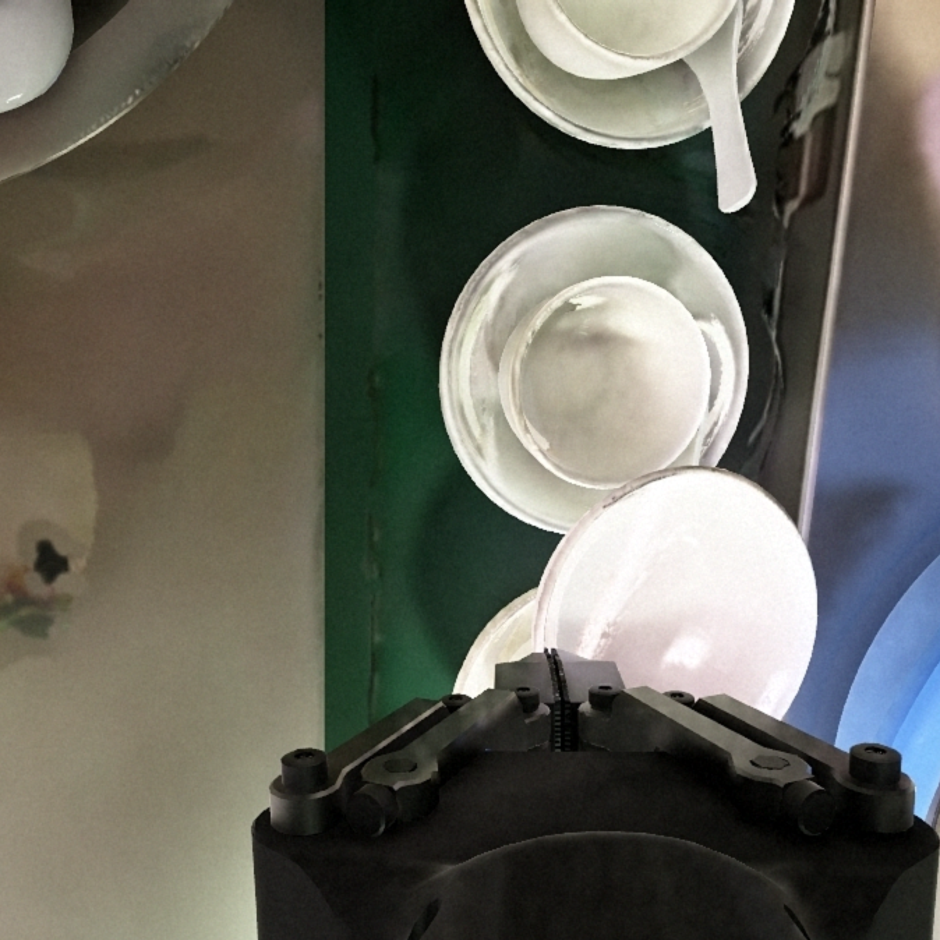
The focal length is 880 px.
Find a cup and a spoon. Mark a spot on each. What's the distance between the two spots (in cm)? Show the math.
Cup: pixel (607, 409), depth: about 34.8 cm
Spoon: pixel (728, 127), depth: about 28.6 cm
Gap across the image: about 8.8 cm
Depth gap = 34.8 - 28.6 = 6.2 cm
Straight-line distance = sqrt(gap across the image^2 + depth gap^2) = sqrt(8.8^2 + 6.2^2) = 10.8 cm
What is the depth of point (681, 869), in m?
0.087
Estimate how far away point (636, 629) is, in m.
0.265
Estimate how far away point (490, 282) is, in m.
0.312
